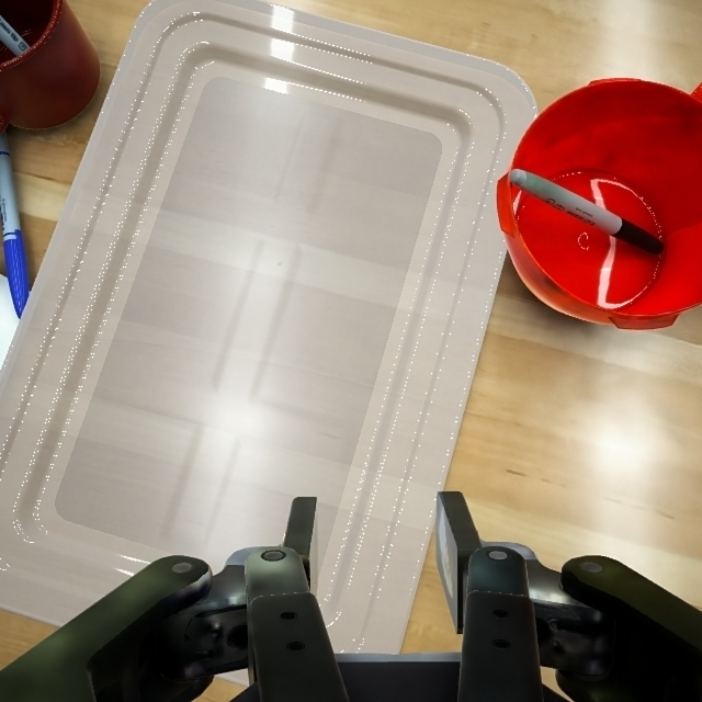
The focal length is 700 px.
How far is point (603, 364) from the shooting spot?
0.441 meters

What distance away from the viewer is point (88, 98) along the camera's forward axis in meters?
0.464

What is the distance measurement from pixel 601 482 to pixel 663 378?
0.252 feet

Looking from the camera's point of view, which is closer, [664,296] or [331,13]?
[664,296]

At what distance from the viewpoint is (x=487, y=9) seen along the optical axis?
0.485 meters

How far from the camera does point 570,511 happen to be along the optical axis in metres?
0.425

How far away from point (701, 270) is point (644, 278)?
41 millimetres

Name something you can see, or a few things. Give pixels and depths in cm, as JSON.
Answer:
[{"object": "gray marker", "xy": [612, 226], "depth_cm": 41.2}]

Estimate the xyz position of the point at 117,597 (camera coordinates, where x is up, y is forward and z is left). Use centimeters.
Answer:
(-4.7, 13.2, 4.4)

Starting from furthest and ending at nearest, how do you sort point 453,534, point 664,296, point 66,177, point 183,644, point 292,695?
point 66,177 → point 664,296 → point 453,534 → point 183,644 → point 292,695

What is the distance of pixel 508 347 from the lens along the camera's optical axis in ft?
1.454

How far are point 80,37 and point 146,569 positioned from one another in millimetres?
402

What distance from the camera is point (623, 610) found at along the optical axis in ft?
0.429

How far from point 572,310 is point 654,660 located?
0.918ft

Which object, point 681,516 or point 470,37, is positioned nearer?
point 681,516

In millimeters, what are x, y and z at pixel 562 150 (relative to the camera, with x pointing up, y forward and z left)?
(126, 438, -133)

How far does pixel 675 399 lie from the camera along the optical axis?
437 mm

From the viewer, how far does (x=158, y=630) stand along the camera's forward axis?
14.0 cm
